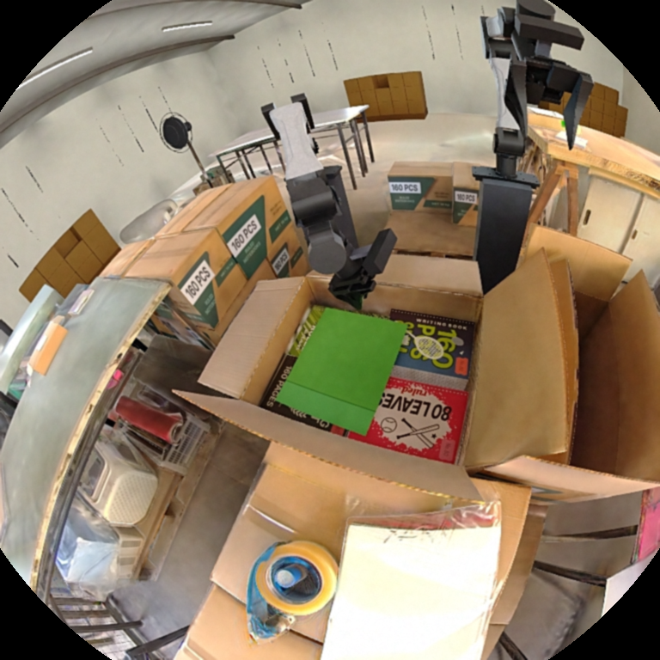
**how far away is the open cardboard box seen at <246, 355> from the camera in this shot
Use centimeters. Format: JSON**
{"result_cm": 57.4}

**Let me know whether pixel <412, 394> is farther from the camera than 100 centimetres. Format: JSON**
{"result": false}

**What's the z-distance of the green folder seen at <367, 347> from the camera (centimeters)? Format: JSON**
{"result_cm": 57.5}

